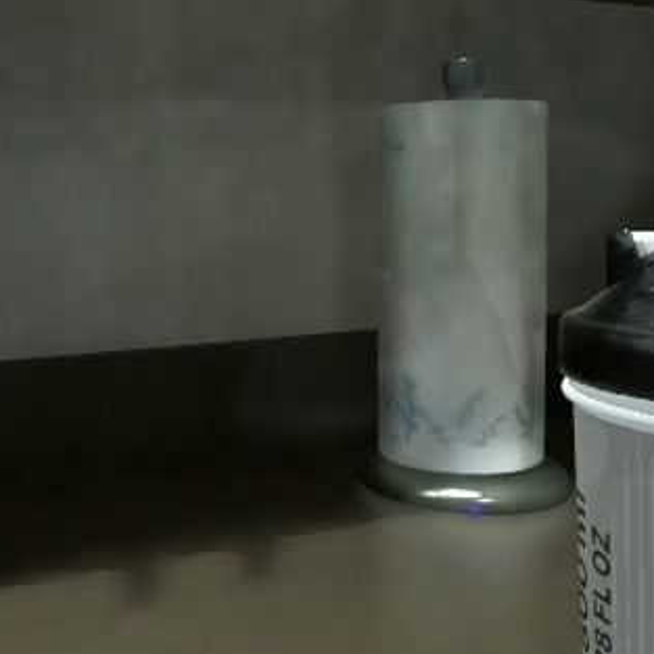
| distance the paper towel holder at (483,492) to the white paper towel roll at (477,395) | 6.9 cm. |
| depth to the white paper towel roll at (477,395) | 72.4 cm. |
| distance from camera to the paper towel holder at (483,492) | 71.8 cm. |
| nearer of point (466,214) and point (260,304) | Point (466,214). |
